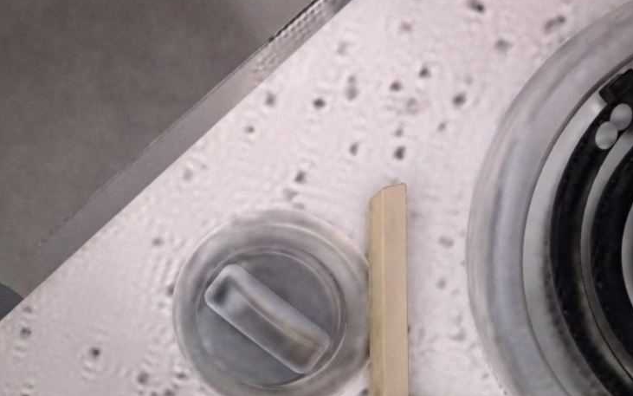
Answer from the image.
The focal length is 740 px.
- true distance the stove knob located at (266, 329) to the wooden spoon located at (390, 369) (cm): 3
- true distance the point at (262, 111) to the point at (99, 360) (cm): 8
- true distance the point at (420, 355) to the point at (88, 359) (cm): 9
